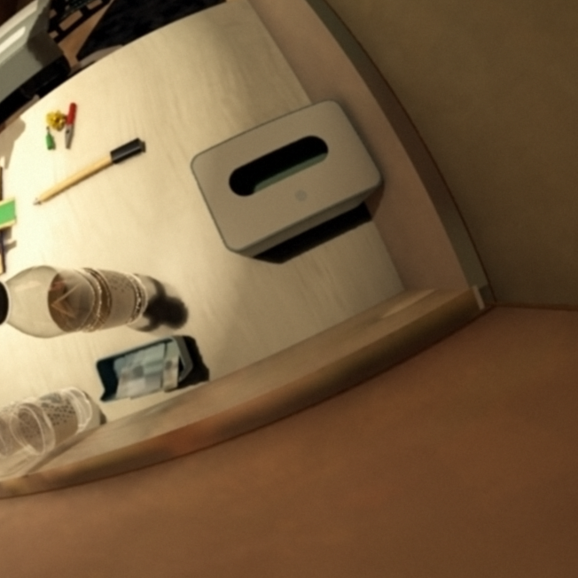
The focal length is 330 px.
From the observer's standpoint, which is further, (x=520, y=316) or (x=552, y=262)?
(x=520, y=316)

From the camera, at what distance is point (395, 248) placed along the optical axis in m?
0.345

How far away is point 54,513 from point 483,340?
0.343 metres

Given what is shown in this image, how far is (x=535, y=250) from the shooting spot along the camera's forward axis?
15.9 centimetres

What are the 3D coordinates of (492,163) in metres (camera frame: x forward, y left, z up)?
(0.163, -0.125, 0.076)

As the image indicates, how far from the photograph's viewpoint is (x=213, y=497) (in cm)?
14.7

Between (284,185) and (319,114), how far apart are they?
83 millimetres

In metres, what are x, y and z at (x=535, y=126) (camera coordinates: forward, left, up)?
(0.116, -0.123, 0.081)

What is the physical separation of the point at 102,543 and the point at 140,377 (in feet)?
0.717

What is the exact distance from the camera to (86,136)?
37.5cm

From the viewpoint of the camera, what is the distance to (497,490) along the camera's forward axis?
0.072 metres

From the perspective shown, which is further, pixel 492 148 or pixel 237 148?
pixel 237 148

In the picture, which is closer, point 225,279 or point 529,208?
point 529,208

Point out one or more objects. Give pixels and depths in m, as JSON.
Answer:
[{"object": "blue grey tissue box", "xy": [244, 251], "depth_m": 0.290}, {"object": "small blue box", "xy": [111, 370], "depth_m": 0.363}, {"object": "clear bottle", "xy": [10, 431], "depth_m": 0.220}, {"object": "rod", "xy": [121, 156], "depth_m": 0.361}]

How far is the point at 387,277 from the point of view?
1.228 feet

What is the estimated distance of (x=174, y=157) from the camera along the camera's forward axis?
0.375 metres

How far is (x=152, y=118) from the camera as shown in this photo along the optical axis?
0.375 metres
